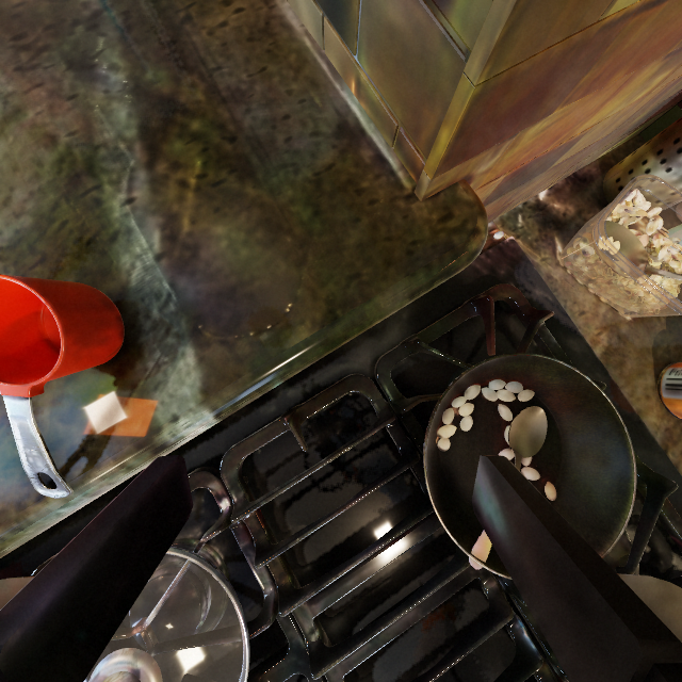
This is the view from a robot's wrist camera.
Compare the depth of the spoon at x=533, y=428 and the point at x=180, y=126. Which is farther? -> The spoon at x=533, y=428.
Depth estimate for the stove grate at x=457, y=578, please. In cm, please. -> Estimated at 26.4cm.
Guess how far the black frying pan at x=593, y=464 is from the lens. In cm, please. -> Roughly 24.0cm.
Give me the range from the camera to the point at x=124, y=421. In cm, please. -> 14.1cm, roughly.
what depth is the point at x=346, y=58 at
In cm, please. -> Around 16.2cm.
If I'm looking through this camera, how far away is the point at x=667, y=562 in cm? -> Somewhere near 30.1cm.
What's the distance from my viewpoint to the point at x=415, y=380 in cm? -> Somewhere near 31.7cm.
